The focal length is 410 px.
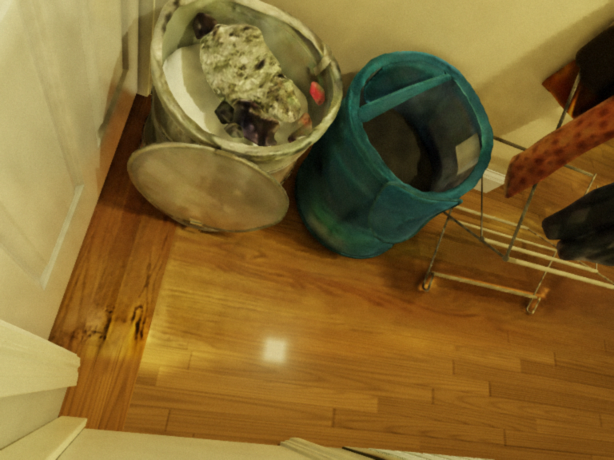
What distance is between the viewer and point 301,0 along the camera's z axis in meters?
1.040

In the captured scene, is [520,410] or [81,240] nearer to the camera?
[81,240]

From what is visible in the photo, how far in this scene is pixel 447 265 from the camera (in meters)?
1.572

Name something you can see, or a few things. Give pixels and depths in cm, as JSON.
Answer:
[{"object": "teal hamper", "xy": [340, 218], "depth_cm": 116.4}, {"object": "mottled cloth", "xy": [230, 62], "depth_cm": 95.9}]

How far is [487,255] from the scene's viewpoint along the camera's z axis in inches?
65.68

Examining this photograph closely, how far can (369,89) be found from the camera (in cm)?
100.8

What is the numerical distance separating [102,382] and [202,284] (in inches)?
13.69

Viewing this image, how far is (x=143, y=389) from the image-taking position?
1.054 metres

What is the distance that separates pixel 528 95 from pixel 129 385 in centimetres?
140.1

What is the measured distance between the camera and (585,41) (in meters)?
1.054

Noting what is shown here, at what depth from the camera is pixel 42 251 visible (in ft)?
2.521

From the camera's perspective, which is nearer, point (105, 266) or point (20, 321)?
point (20, 321)

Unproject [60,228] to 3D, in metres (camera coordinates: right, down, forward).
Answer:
(-0.509, -0.004, 0.844)

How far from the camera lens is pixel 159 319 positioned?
3.680ft

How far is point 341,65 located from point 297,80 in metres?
0.165

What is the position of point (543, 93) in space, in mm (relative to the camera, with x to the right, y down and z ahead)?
(710, -412, 1230)

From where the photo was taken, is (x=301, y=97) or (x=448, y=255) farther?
(x=448, y=255)

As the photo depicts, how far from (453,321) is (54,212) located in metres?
1.300
